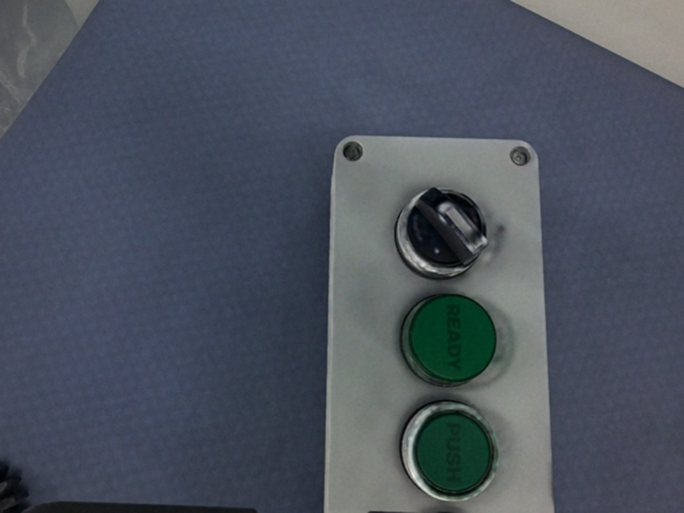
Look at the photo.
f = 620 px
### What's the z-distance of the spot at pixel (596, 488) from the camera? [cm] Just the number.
25.7

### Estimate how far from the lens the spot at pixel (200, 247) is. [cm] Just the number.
27.1

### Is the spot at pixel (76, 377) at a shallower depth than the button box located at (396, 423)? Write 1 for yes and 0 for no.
0

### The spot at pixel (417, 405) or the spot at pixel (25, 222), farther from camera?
spot at pixel (25, 222)

